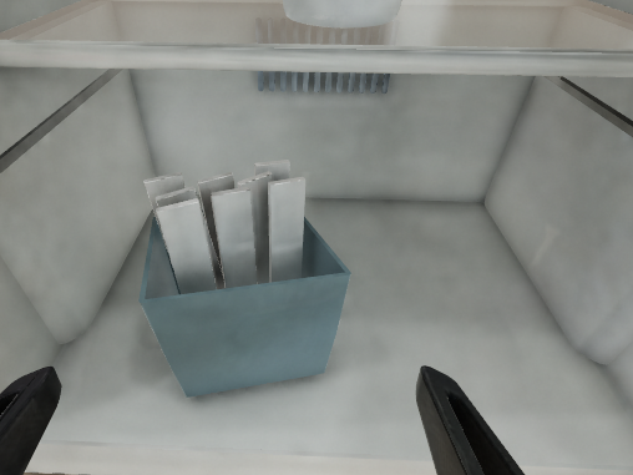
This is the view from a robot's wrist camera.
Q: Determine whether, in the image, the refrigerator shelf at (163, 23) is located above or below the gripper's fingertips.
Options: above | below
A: above
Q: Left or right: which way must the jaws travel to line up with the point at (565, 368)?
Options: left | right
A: right
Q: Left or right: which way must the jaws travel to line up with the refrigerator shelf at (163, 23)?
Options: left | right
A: left
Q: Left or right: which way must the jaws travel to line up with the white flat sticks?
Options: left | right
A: left
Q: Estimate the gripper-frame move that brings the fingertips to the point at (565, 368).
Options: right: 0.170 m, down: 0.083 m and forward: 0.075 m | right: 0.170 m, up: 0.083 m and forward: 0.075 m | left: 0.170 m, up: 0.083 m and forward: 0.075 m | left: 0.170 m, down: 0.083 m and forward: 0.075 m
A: right: 0.170 m, down: 0.083 m and forward: 0.075 m
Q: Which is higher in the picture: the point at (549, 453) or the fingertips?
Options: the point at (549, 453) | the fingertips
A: the fingertips
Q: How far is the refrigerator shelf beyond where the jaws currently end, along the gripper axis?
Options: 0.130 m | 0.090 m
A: 0.130 m
